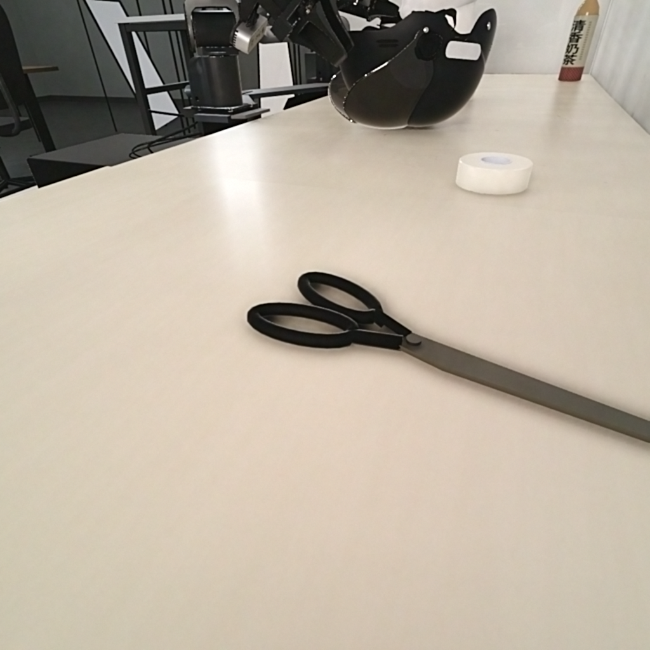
From where the picture was taken, the tea bottle @ [581, 24] is about 114 centimetres away.
The depth at the scissors @ [413, 346] is 21 centimetres.
Given the black helmet @ [385, 72] and the tape roll @ [483, 165], the farther one from the lens is the black helmet.
The surface at [454, 75] is at a depth of 61 centimetres.
Along the camera's viewing axis, the surface at [55, 224] is 38 centimetres out.
The distance from the camera to the surface at [180, 256] minus the distance to the surface at [311, 400] comes out to 13 centimetres.
